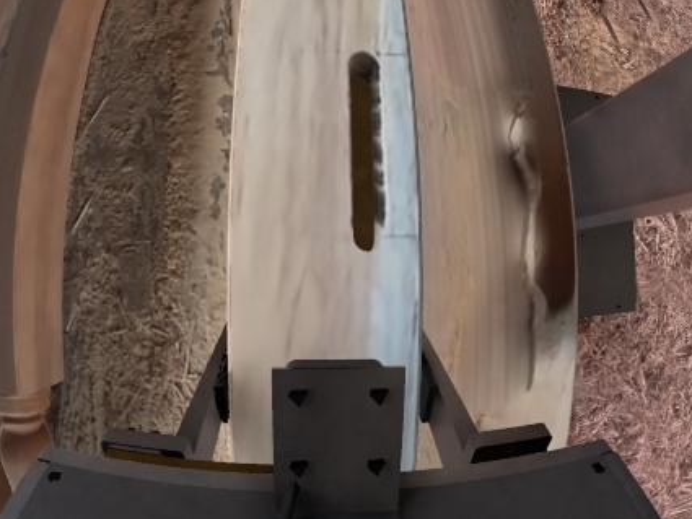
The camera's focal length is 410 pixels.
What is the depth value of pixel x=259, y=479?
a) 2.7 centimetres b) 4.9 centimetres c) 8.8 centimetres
c
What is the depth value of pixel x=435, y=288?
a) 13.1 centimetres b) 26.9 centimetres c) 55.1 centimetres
b
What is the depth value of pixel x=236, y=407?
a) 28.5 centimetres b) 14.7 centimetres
b
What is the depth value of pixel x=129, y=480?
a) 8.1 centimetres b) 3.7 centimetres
a
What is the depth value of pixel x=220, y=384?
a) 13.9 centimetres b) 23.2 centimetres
a
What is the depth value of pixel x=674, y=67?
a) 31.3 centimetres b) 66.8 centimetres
a
